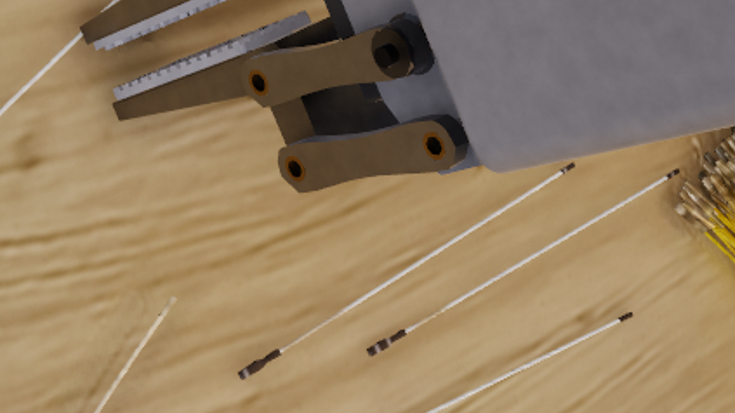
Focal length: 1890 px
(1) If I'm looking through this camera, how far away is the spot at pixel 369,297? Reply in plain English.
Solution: That's 49.9 cm.
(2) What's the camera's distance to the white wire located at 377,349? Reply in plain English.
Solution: It's roughly 49.6 cm from the lens.
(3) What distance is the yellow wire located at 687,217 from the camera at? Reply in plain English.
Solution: I'd say 57.6 cm.
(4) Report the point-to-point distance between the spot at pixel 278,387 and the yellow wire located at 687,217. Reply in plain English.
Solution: Roughly 16.0 cm.
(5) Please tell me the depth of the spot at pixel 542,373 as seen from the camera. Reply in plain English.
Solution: 53.4 cm.
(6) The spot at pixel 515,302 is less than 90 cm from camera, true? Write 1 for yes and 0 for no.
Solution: 1
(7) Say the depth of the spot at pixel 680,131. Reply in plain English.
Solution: It's about 32.7 cm away.
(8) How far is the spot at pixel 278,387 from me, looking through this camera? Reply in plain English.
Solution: The spot at pixel 278,387 sits about 47.7 cm away.
